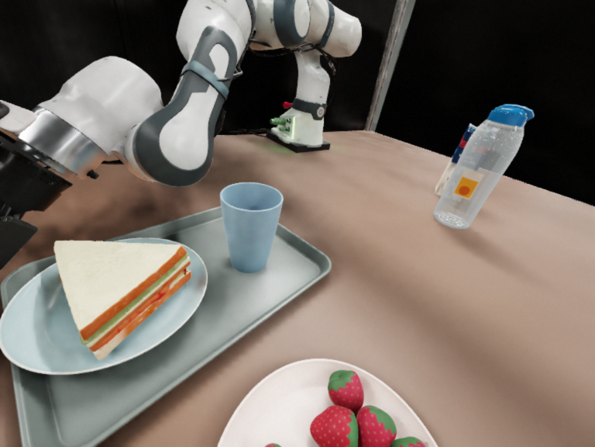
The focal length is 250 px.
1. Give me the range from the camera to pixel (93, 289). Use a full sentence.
Pixel (93, 289) appears at a camera distance of 226 mm.
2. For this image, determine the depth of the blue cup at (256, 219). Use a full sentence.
Looking through the camera, the blue cup at (256, 219) is about 297 mm away.
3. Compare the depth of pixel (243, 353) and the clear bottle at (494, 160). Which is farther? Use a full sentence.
As for pixel (243, 353) and the clear bottle at (494, 160), the farther away is the clear bottle at (494, 160).
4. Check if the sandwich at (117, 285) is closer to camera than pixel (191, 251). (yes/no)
yes
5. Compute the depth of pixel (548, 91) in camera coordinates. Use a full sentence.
The camera sees pixel (548, 91) at a depth of 919 mm.
